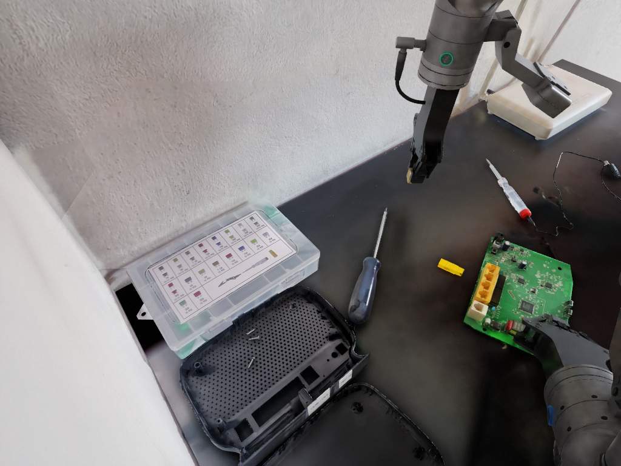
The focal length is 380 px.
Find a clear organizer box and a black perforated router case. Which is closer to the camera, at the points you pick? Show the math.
Clear organizer box: pixel (225, 256), depth ≈ 45.4 cm
Black perforated router case: pixel (218, 365), depth ≈ 40.2 cm
Depths: 40.2 < 45.4
Closer to the camera: black perforated router case
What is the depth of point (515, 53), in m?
0.384
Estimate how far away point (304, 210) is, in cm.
55.5
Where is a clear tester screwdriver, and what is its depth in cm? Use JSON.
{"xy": [518, 205], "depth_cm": 54.7}
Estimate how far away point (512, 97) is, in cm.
68.4
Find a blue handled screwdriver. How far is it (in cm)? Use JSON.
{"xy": [364, 307], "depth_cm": 42.5}
